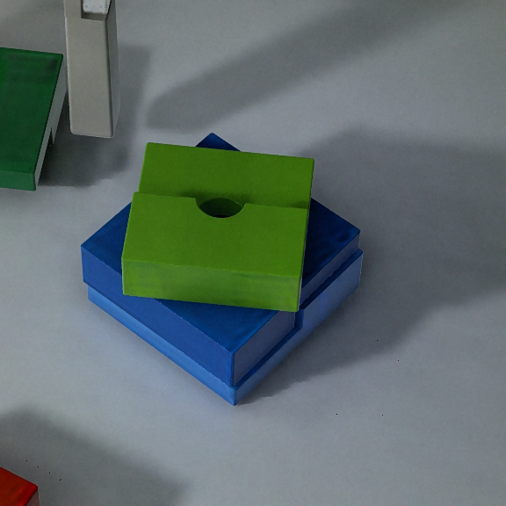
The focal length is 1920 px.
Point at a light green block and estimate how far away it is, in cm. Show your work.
Pixel: (200, 269)
Endpoints: (129, 217), (306, 235)
Size in the image = √((306 - 129)² + (235 - 217)²) = 178 px
Physical size ≈ 5.9 cm
Depth = focal length · physical size / size in the image = 1920 · 5.9 / 178 = 63.6 cm
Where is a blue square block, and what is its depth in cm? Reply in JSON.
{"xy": [252, 336], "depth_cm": 63.7}
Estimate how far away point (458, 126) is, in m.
0.740
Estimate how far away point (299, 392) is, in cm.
66.1
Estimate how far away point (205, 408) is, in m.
0.655
